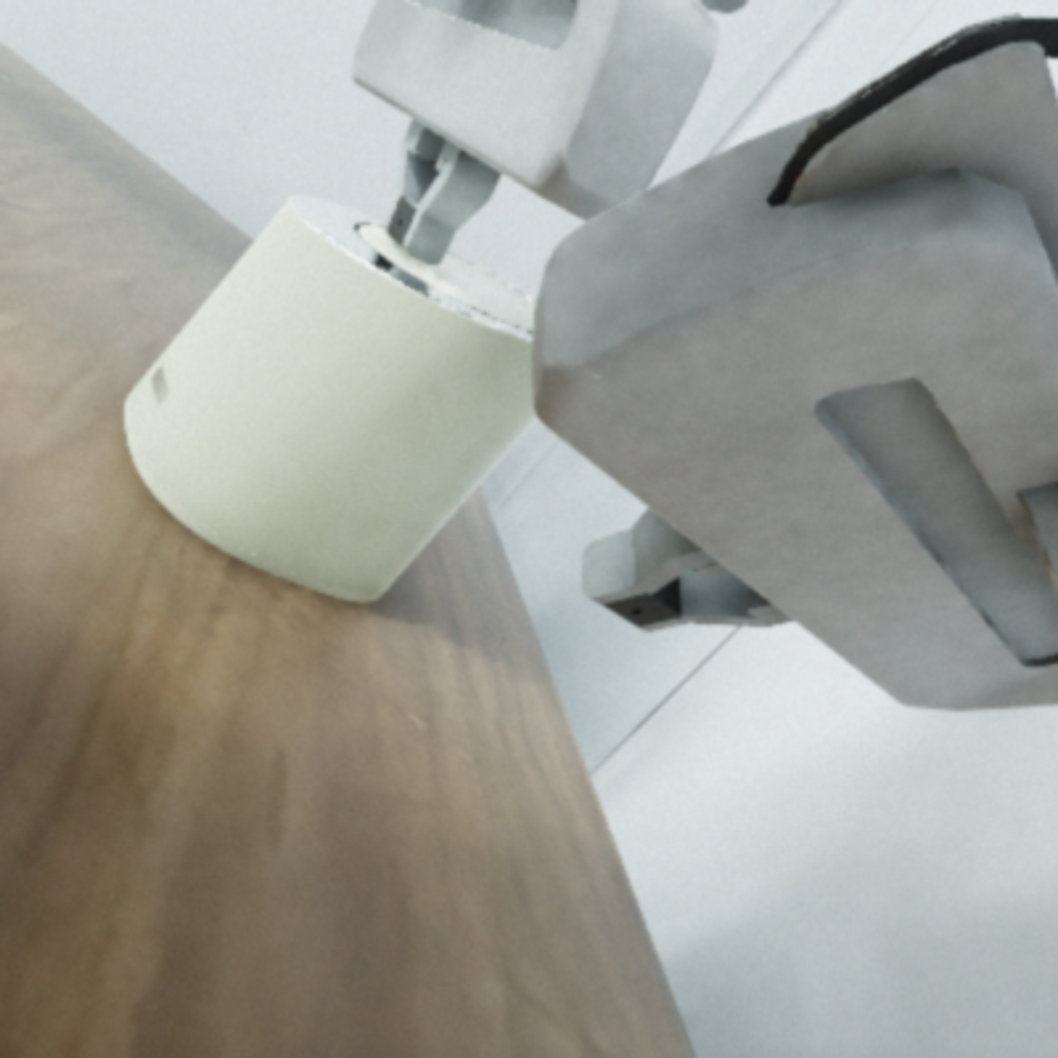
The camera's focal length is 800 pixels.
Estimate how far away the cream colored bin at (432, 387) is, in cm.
33.0
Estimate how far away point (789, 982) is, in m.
0.346
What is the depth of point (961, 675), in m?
0.223
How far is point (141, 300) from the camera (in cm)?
48.5
